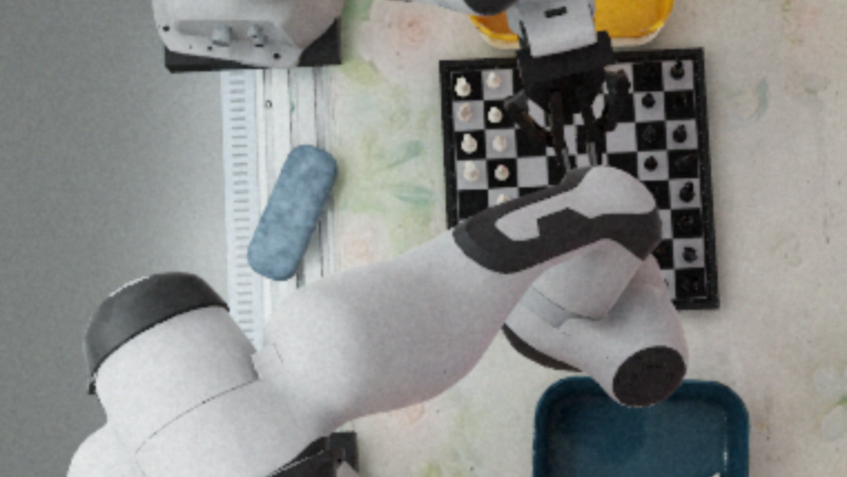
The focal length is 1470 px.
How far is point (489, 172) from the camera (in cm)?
172.0
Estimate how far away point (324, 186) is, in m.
1.700
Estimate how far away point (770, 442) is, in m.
1.715
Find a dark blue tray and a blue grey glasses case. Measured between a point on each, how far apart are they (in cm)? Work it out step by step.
Dark blue tray: at (707, 422), depth: about 171.2 cm
Blue grey glasses case: at (290, 217), depth: about 169.0 cm
Offset across the image: about 53.6 cm
Depth offset = 171.2 - 169.0 = 2.2 cm
Distance = sqrt(offset across the image^2 + depth offset^2) = sqrt(53.6^2 + 2.2^2) = 53.6 cm
